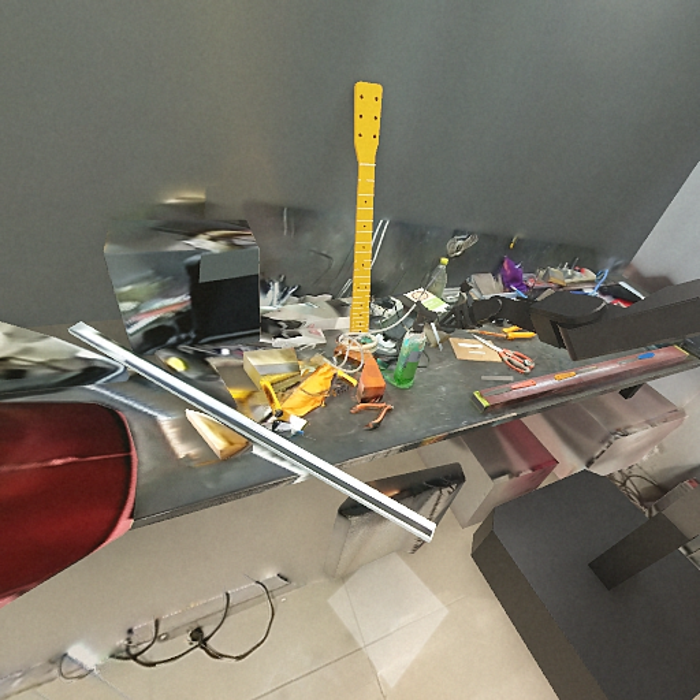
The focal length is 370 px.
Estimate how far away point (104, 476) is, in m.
0.694
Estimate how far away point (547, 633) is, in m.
1.099
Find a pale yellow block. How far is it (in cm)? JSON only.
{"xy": [259, 365], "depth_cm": 90.5}
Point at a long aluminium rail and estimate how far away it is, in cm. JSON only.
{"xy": [282, 447], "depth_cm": 78.6}
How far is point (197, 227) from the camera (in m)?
0.912
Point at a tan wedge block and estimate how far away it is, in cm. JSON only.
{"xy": [207, 427], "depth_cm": 78.9}
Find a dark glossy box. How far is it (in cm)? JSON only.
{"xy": [187, 259], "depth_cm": 83.4}
